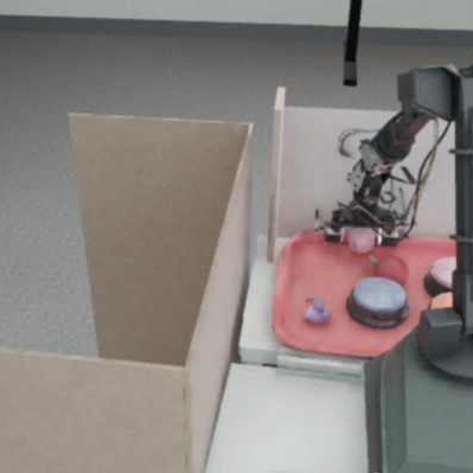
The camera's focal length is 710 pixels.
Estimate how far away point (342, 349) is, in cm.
93.6
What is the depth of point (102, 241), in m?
1.275
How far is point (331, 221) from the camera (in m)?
1.110
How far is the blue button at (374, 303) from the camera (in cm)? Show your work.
Physical size ≈ 8.5 cm
Opposite edges: (346, 303), (407, 303)
Size in the image = 407 − 346 = 61 px
Distance from the camera = focal length × physical size ÷ size in the image = 710 × 8.5 ÷ 61 = 98.9 cm
